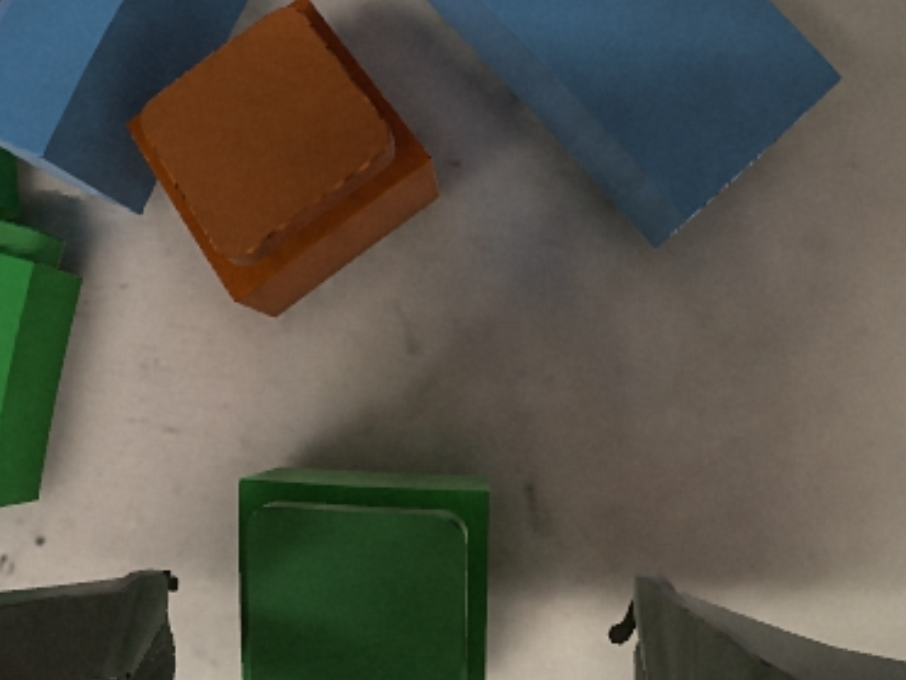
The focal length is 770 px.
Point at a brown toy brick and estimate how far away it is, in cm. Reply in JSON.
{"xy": [291, 198], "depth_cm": 9.1}
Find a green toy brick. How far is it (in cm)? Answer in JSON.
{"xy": [398, 564], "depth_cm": 8.4}
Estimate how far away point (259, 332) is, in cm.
11.3
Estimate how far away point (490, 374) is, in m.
0.112
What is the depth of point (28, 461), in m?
0.103
